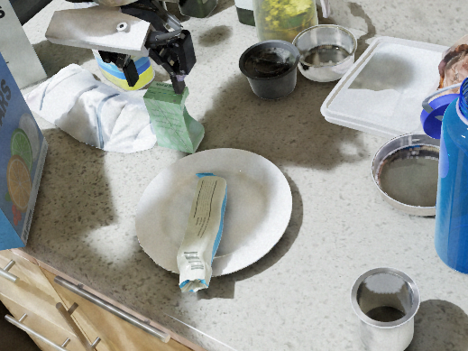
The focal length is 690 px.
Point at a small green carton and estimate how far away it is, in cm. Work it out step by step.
Position in the image: (165, 106)
Edges: (163, 82), (186, 152)
Span in the image = √((186 - 163)² + (152 - 82)²) = 74 px
Physical span ≈ 11.8 cm
Depth = focal length × physical span / span in the image = 690 × 11.8 / 74 = 110.0 cm
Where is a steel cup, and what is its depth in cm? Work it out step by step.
Position in the image: (390, 324)
Edges: (352, 308), (419, 308)
Span in the image = 419 - 352 = 67 px
Physical span ≈ 7.2 cm
Depth = focal length × physical span / span in the image = 690 × 7.2 / 67 = 74.1 cm
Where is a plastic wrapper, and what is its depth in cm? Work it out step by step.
Position in the image: (206, 211)
Edges: (185, 230), (220, 238)
Span in the image = √((220 - 185)² + (238 - 230)²) = 36 px
Physical span ≈ 4.8 cm
Depth = focal length × physical span / span in the image = 690 × 4.8 / 36 = 92.0 cm
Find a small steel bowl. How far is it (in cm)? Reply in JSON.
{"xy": [325, 41], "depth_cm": 118.7}
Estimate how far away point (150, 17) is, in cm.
87.3
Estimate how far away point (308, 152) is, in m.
1.037
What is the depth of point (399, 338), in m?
0.776
